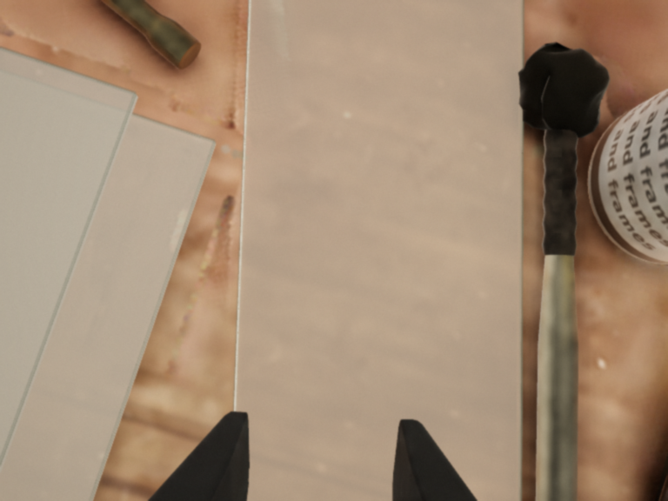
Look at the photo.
between the spot at [235, 494] and the spot at [553, 241] which is further from camera
1. the spot at [235, 494]
2. the spot at [553, 241]
2
Is the spot at [628, 296] less than 0.1m from the camera?
1. No
2. Yes
1
Give me the depth of the spot at [633, 405].
1. 0.880m
2. 0.201m
3. 0.420m
4. 1.844m
2
Give the depth of the spot at [195, 437] relative to the camera.
1. 0.193m
2. 0.110m
1
Taking 0.1m as the threshold, is the spot at [644, 267] beyond it from the camera?
1. No
2. Yes
2
distance camera the spot at [239, 132]
1. 0.453m
2. 0.301m
3. 0.200m
3
